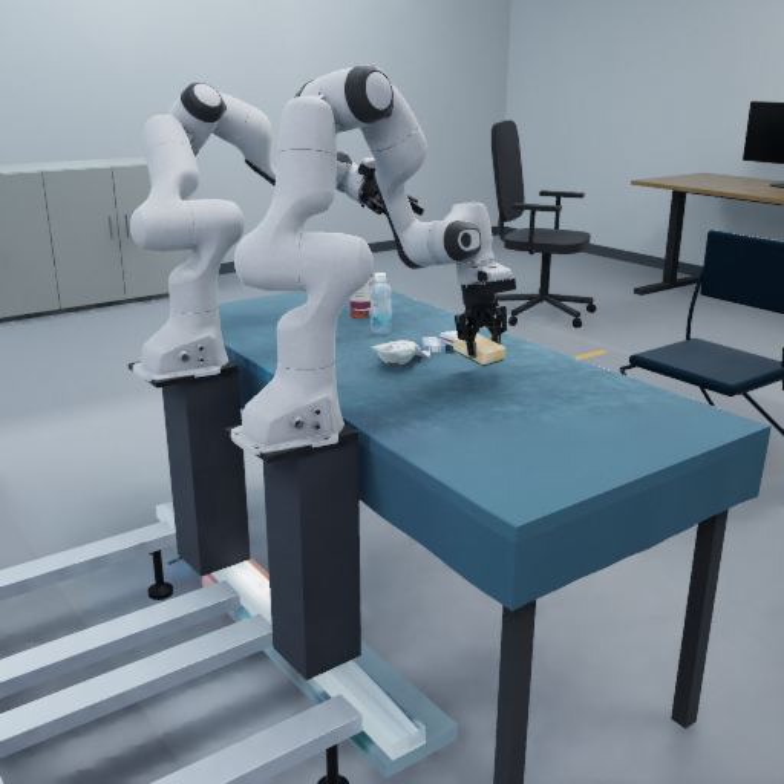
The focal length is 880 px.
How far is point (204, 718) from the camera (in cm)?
202.4
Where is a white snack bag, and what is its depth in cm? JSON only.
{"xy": [397, 352], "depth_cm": 204.1}
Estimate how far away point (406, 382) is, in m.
2.02
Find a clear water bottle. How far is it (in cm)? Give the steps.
Position in the image: (382, 326)
Edges: (380, 281), (380, 333)
Span in the image = 333 - 281 = 52 px
True span ≈ 13.8 cm
Depth = focal length × true span / span in the image = 880 × 13.8 / 52 = 233.5 cm
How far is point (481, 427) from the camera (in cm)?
176.1
